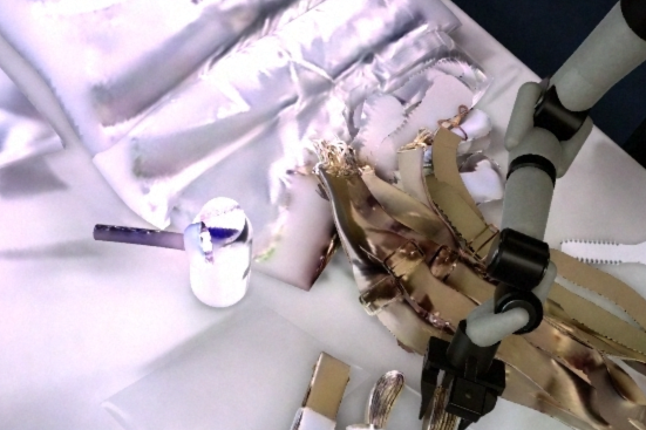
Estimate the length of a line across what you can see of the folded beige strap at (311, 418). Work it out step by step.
Actual size ≈ 5.2 cm
Edge pixels: (296, 413), (335, 426)
Apparent size = √((335 − 296)² + (426 − 413)²) = 41 px
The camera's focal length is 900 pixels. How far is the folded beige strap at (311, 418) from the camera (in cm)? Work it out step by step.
Depth = focal length × actual size ÷ apparent size = 900 × 5.2 ÷ 41 = 114.1 cm
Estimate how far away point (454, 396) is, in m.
1.043
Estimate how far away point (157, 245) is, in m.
1.025
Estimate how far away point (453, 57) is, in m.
1.467
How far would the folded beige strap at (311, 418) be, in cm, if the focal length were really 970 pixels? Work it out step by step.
Depth = focal length × actual size ÷ apparent size = 970 × 5.2 ÷ 41 = 123.0 cm
